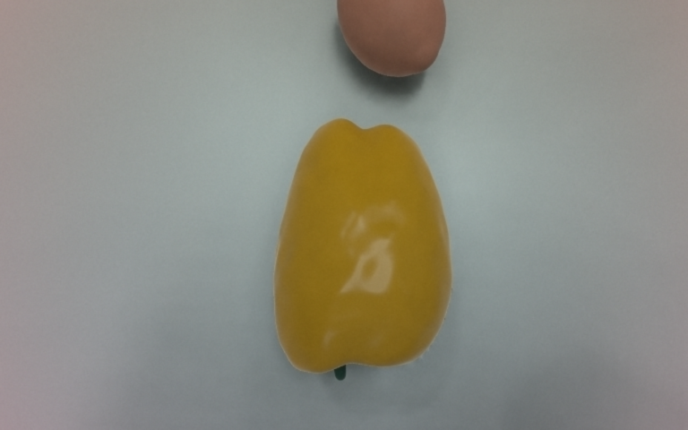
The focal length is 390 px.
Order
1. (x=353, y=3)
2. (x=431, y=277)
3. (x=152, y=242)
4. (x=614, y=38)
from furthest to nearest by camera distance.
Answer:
(x=614, y=38) > (x=152, y=242) > (x=353, y=3) > (x=431, y=277)

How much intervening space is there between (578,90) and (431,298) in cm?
17.0

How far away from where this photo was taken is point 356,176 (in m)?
0.146

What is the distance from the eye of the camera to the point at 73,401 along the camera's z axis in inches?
7.64

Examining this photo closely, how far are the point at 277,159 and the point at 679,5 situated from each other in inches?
10.16

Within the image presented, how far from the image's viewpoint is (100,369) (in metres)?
0.197

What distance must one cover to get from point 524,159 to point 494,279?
6.9 cm

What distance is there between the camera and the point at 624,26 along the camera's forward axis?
232mm

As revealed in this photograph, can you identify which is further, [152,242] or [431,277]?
[152,242]

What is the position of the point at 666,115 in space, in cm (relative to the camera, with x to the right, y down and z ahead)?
(18.4, -5.7, 22.2)

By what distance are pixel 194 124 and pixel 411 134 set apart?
0.123 m

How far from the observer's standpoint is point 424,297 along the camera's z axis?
13.5cm

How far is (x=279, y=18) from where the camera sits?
0.234 meters

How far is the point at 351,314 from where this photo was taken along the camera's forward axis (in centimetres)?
13.2

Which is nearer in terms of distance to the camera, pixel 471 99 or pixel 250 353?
pixel 250 353

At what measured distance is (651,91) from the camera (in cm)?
22.5

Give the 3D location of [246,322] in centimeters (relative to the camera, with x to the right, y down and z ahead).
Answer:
(-5.0, 5.6, 20.1)

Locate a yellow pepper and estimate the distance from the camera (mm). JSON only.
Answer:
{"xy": [361, 258], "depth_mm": 133}
